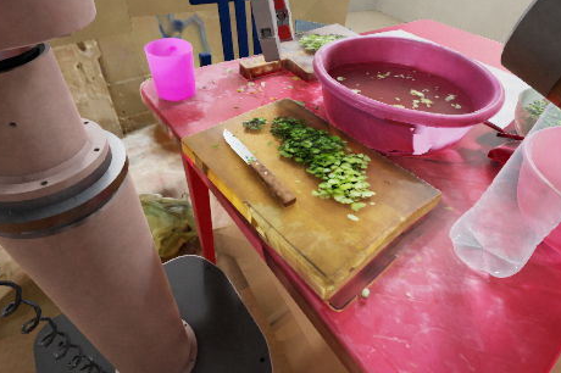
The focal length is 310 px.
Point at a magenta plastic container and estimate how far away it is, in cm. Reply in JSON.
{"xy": [177, 71], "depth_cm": 62.9}
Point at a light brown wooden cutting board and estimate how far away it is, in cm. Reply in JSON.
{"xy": [309, 235], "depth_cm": 39.6}
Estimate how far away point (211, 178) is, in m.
0.49
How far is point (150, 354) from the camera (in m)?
0.58
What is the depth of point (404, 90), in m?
0.64
